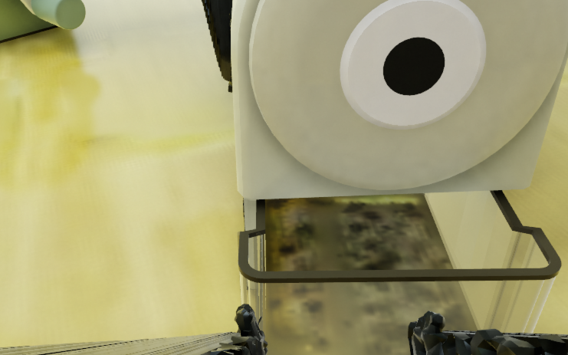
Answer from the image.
Q: Along the viewing direction, how far away is pixel <313, 31>, in m?
A: 0.075 metres
Q: Depth reading at pixel <513, 277>, in m?
A: 0.082 metres
Q: Tell me the distance between the camera and pixel <292, 251>. Give it in m.
A: 0.125 metres
Q: What's the 3D distance pixel <313, 31> to pixel <292, 251>, in m?
A: 0.061 metres
